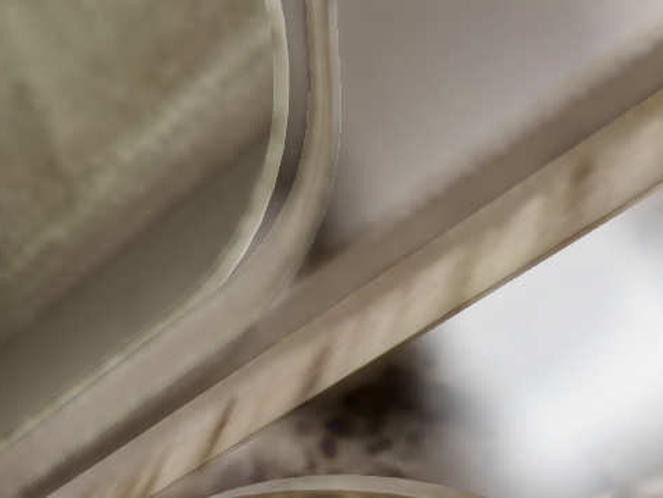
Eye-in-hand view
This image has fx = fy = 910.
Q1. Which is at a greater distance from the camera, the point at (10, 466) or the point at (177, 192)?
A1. the point at (177, 192)

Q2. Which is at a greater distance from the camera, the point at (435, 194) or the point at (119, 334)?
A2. the point at (119, 334)

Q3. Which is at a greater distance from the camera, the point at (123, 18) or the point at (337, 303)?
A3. the point at (123, 18)

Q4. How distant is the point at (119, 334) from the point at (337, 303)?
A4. 0.072 meters

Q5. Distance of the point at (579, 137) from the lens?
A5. 0.162 meters

